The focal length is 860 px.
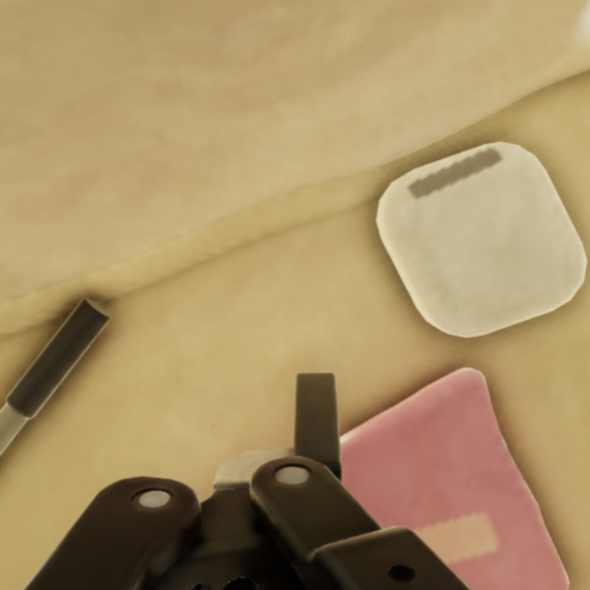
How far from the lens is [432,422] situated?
0.650 feet

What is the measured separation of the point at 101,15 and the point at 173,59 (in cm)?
1.8

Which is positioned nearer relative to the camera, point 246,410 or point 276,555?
point 276,555

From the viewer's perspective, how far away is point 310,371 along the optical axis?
209 millimetres

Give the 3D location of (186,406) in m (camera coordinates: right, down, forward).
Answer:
(-0.026, 0.027, 0.208)

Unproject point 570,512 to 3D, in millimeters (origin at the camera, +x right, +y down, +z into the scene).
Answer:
(68, 54, 213)

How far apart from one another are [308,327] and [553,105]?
8.0 centimetres

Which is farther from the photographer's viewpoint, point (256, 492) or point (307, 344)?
point (307, 344)

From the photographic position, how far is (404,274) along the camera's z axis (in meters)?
0.193

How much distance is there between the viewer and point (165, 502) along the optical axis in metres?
0.112

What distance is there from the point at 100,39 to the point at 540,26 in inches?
3.38

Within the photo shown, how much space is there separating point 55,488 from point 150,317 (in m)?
0.048

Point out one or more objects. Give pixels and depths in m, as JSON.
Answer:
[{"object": "pen", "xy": [91, 323], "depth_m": 0.197}, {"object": "white case", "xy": [495, 228], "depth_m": 0.186}]

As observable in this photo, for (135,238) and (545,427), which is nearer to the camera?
(135,238)

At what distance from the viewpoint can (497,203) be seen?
185mm

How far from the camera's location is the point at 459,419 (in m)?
0.199

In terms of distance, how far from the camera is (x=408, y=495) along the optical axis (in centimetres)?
19.9

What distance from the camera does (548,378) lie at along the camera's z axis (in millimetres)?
211
